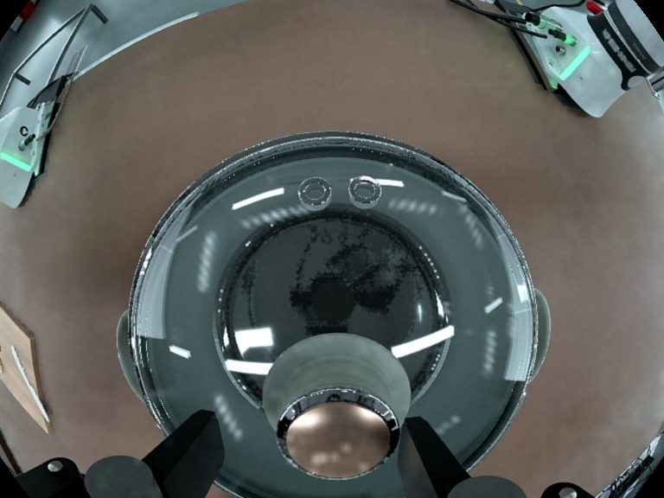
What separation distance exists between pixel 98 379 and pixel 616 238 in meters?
0.850

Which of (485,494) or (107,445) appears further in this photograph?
(107,445)

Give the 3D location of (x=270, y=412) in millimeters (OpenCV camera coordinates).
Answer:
(-25, 67, 95)

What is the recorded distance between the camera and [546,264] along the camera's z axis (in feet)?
0.875

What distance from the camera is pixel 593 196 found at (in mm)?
271

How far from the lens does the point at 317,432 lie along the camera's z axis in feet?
0.224

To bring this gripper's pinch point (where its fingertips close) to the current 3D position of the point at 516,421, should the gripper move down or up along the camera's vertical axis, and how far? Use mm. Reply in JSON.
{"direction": "down", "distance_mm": 173}

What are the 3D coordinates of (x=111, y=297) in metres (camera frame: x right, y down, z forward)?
(-0.289, 0.064, 0.266)

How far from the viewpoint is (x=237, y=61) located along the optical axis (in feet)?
0.915

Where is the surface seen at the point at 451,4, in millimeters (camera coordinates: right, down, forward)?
(199, -406, 285)

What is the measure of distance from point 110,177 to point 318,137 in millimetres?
333

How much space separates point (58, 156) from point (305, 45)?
456 mm

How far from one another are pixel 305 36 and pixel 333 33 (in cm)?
3.7

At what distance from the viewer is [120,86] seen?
280 mm

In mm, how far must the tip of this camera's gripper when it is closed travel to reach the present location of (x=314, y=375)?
23

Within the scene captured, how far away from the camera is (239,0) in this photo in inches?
43.17

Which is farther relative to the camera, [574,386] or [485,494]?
[574,386]

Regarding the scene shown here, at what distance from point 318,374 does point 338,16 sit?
0.420 m

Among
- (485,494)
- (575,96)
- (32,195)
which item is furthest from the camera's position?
(32,195)

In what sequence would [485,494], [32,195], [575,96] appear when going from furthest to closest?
[32,195] > [575,96] > [485,494]

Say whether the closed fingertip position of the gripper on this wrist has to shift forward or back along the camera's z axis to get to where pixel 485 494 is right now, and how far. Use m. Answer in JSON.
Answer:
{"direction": "back", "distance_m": 0.046}

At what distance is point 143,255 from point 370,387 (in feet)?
0.441

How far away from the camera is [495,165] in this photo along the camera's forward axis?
27.2 cm

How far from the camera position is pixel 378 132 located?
0.897 ft

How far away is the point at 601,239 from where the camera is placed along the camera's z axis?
26.8 cm

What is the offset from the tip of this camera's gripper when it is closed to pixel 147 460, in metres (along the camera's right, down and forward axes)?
(-0.039, -0.012, -0.037)

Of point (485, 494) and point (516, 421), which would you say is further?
point (516, 421)
